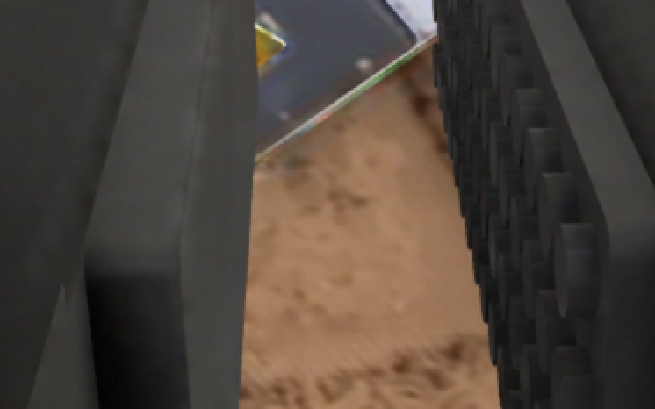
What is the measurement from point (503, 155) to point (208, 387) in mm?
20

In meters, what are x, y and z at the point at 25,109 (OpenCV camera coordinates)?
(-0.011, -0.003, 0.058)

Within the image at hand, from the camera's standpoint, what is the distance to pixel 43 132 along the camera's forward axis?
0.056 m

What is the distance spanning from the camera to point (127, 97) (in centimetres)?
6.1

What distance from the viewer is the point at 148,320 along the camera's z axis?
2.00 inches

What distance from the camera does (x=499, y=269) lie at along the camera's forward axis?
0.239 feet

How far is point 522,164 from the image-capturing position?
6.4cm

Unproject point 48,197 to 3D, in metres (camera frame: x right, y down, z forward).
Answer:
(-0.009, 0.000, 0.051)

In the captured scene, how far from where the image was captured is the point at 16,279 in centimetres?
4.6

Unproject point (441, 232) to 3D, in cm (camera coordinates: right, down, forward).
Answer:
(1.5, 0.4, 21.4)

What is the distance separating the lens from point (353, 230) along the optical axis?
21.6 cm

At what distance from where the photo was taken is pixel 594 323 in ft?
0.175

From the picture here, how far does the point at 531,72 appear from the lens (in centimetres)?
6.7
